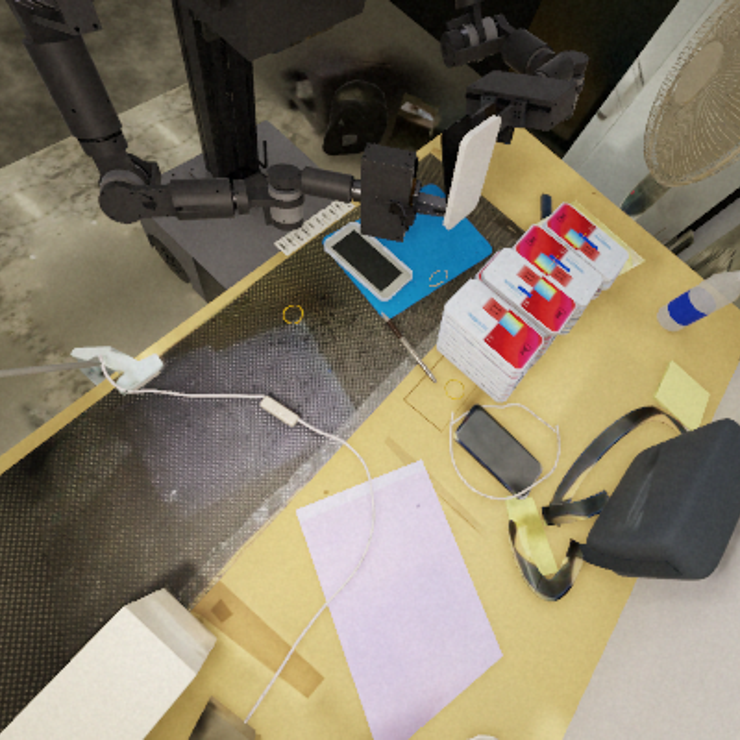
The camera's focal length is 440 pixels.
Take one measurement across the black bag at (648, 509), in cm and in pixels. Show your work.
True size ≈ 40.0 cm
Edge pixels: (553, 601), (738, 423)
Size in the image = √((738 - 553)² + (601 - 423)²) = 257 px
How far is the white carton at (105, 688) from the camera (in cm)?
41.5
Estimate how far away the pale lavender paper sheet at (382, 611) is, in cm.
65.7
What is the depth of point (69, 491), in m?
0.605
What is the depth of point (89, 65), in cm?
62.0
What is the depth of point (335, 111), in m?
1.955
